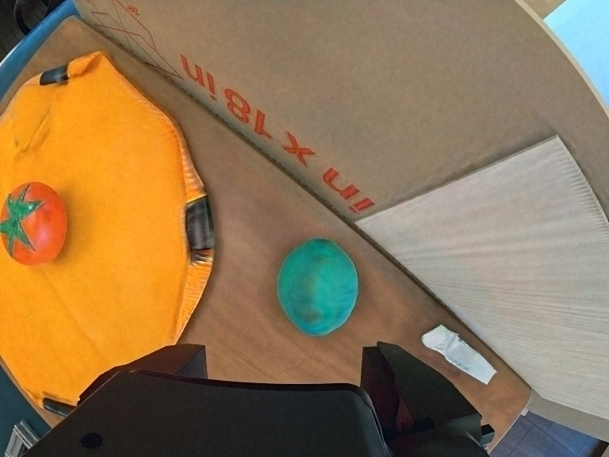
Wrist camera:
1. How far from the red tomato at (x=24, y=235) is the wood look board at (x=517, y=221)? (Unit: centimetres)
25.0 cm
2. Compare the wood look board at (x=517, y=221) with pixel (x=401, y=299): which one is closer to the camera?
the wood look board at (x=517, y=221)
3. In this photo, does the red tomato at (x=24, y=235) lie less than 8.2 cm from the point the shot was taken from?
no
